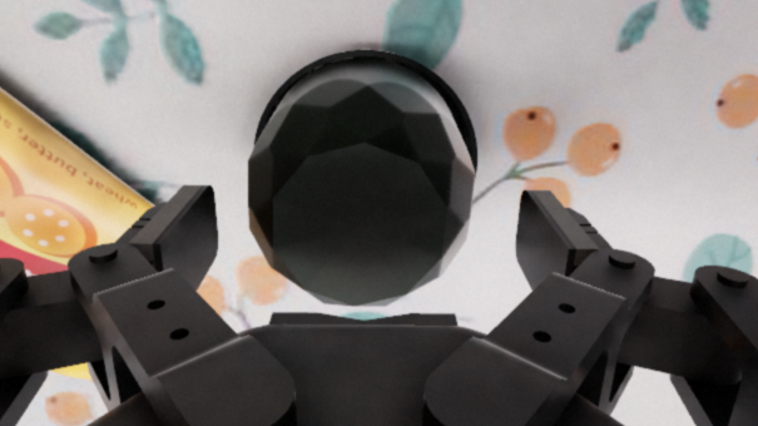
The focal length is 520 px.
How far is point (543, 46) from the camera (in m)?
0.200
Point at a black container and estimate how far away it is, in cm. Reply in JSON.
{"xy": [361, 233], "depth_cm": 14.6}
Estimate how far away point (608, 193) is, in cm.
22.0
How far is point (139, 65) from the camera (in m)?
0.198
